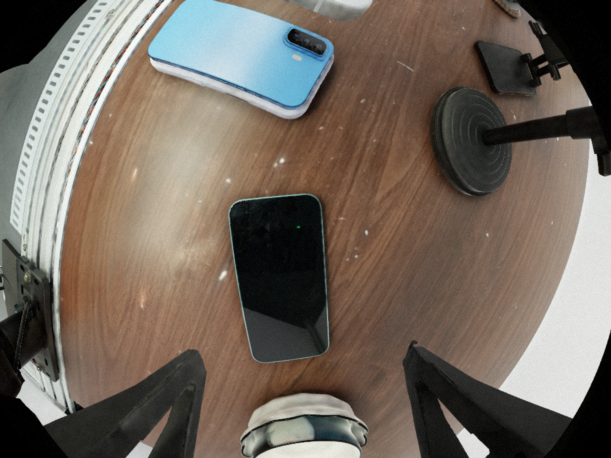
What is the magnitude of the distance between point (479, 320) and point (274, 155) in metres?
0.303

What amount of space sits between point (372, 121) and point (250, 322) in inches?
7.72

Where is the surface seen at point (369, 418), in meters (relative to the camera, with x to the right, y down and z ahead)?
(0.083, 0.249, 0.243)

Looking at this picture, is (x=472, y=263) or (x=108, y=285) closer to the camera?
(x=108, y=285)

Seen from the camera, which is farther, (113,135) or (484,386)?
(113,135)

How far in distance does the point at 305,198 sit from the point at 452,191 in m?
0.144

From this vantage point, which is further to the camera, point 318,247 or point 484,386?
point 318,247

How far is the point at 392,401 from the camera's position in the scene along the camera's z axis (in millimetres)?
241

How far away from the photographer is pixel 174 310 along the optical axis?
191mm

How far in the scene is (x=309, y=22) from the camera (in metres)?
0.164

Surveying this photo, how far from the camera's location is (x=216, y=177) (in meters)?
0.179

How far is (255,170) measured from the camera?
0.595ft

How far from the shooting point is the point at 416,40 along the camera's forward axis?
175mm

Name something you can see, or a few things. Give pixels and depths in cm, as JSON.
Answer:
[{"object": "black folding phone stand", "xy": [497, 61], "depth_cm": 17.8}, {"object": "white scalloped bowl", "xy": [269, 415], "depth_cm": 18.1}]

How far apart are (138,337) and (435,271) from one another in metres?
0.310

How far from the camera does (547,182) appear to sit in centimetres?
22.3

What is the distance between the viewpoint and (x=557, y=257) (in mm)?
251

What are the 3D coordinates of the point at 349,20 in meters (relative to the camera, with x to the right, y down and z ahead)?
(0.014, -0.066, 0.056)
